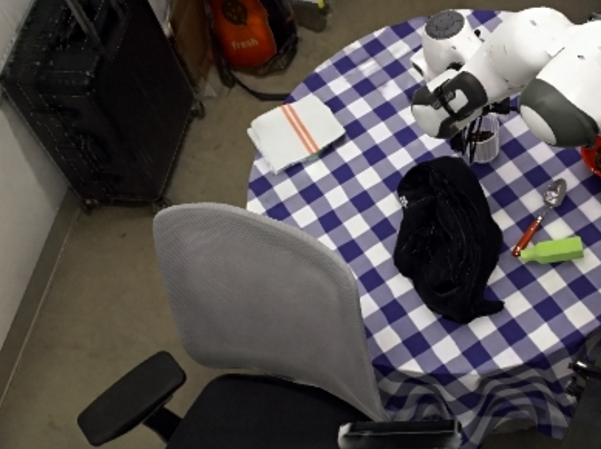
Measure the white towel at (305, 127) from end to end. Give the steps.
Actual size ≈ 18.2 cm
Edge pixels: (259, 151), (333, 114)
Size in the image = sqrt((333 - 259)^2 + (151 - 114)^2) = 83 px
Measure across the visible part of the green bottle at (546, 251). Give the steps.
Actual size ≈ 11.8 cm
Edge pixels: (520, 255), (582, 246)
Size in the image = sqrt((582 - 520)^2 + (255 - 246)^2) = 63 px
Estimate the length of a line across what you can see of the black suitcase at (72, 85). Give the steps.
Actual size ≈ 47.8 cm
Edge pixels: (24, 119), (161, 26)
Size in the image = sqrt((161 - 24)^2 + (119 - 26)^2) = 166 px
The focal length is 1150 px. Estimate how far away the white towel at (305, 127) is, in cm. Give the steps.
Distance from the camera = focal length * actual size / size in the image = 1150 * 18.2 / 83 = 252.2 cm
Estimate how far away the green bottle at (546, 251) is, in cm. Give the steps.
Distance from the camera = focal length * actual size / size in the image = 1150 * 11.8 / 63 = 215.4 cm
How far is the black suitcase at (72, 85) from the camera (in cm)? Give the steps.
Distance from the camera = focal length * actual size / size in the image = 1150 * 47.8 / 166 = 331.1 cm
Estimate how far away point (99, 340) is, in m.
3.283
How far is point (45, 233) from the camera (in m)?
3.399
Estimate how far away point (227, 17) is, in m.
3.524
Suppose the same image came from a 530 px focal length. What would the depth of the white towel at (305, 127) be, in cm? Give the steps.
Distance from the camera = focal length * actual size / size in the image = 530 * 18.2 / 83 = 116.2 cm
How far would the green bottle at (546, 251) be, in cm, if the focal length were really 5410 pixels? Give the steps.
Distance from the camera = focal length * actual size / size in the image = 5410 * 11.8 / 63 = 1013.3 cm
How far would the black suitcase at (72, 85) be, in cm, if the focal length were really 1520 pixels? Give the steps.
Distance from the camera = focal length * actual size / size in the image = 1520 * 47.8 / 166 = 437.7 cm
